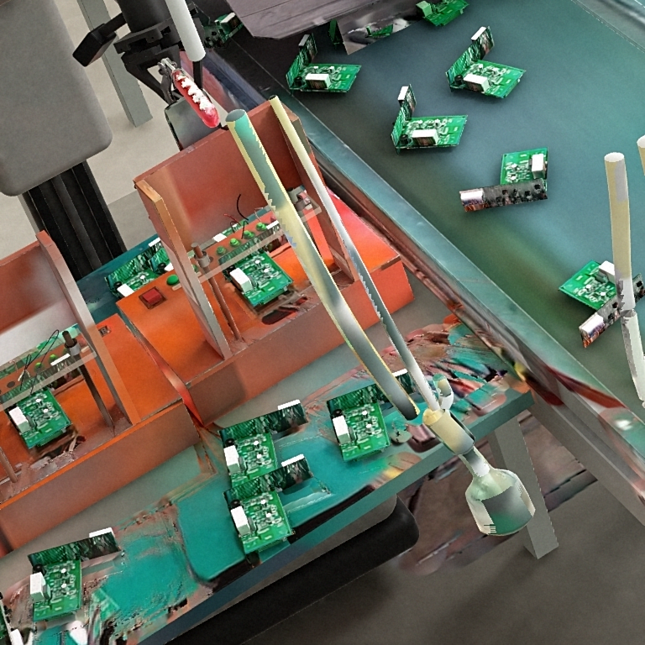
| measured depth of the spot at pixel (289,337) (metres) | 2.73 |
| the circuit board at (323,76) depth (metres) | 3.05 |
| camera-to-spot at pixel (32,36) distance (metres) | 2.92 |
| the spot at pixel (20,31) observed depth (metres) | 2.91 |
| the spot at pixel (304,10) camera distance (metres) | 3.09 |
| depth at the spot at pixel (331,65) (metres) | 3.09 |
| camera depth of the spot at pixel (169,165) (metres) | 2.58 |
